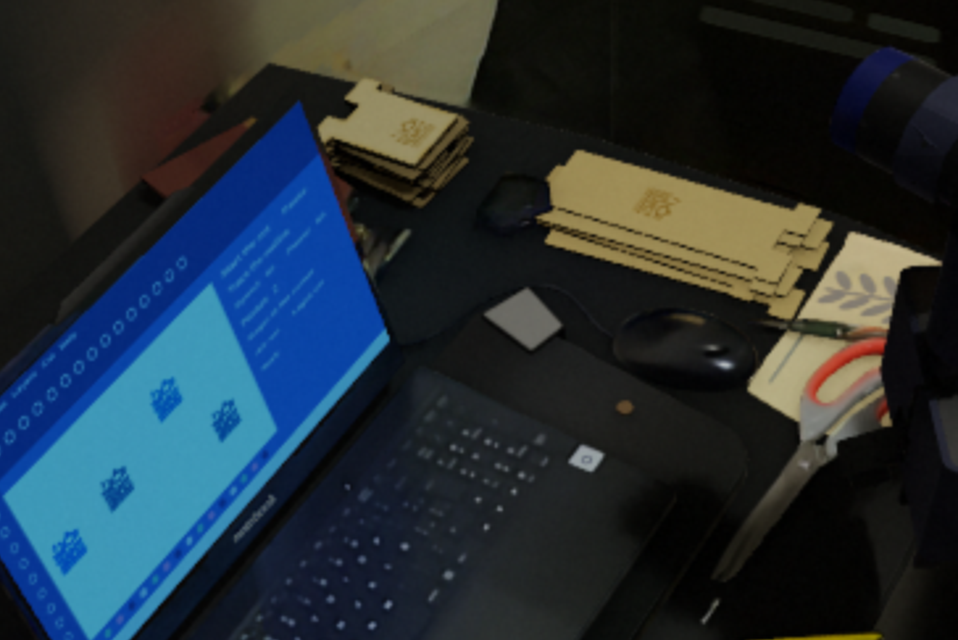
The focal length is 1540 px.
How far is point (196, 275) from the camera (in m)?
1.029
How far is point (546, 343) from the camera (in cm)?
120.8
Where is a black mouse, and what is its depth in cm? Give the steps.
Location: (704, 341)
Endpoints: (613, 350), (754, 350)
Apparent size = 754 - 613 = 141 px
Real size ≈ 10.6 cm
Depth = focal length * real size / apparent size = 1540 * 10.6 / 141 = 115.8 cm
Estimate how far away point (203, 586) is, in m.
1.091
